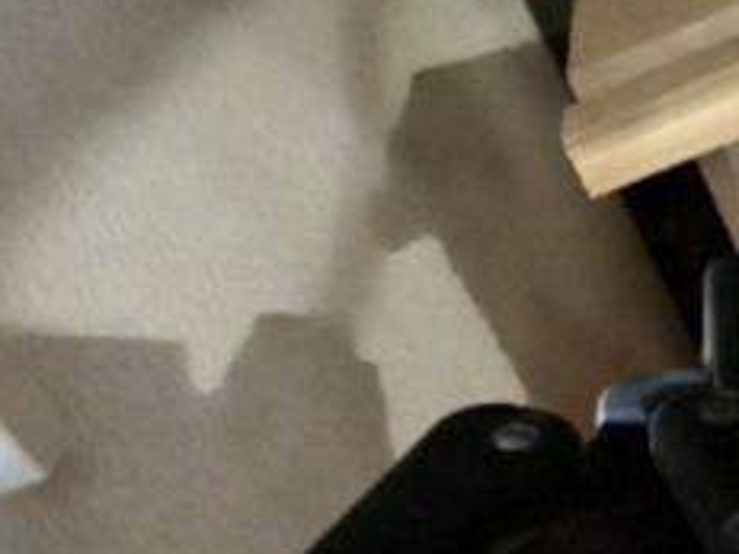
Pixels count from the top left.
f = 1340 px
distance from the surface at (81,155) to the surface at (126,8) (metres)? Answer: 0.067 m
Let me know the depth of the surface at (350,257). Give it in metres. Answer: 0.470 m
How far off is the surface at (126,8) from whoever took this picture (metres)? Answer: 0.399 m
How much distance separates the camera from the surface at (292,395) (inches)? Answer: 15.6 in
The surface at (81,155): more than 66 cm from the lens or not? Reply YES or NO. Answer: NO
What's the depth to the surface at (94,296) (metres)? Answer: 0.331 m
